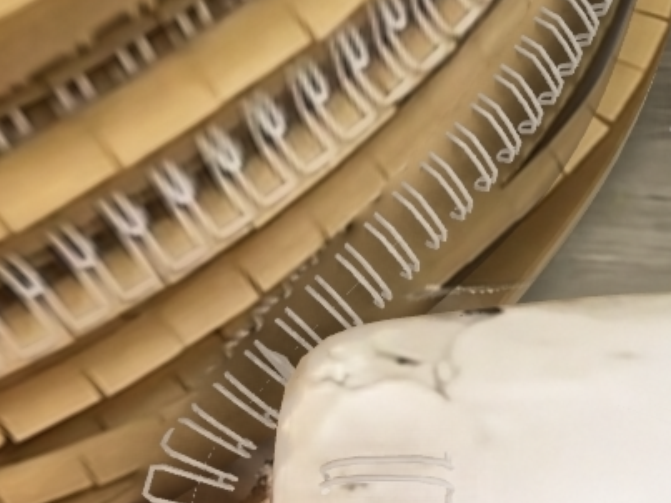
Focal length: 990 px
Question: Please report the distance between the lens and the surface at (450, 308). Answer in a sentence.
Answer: The picture puts the surface at (450, 308) at a depth of 8.9 inches.

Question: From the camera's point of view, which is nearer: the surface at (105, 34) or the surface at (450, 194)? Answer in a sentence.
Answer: Out of the surface at (105, 34) and the surface at (450, 194), closest to the camera is the surface at (105, 34).

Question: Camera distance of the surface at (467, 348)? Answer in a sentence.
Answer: The camera is separated from the surface at (467, 348) by 6.2 inches.

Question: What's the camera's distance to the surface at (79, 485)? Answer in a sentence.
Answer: In this image, the depth of the surface at (79, 485) is roughly 7.5 inches.

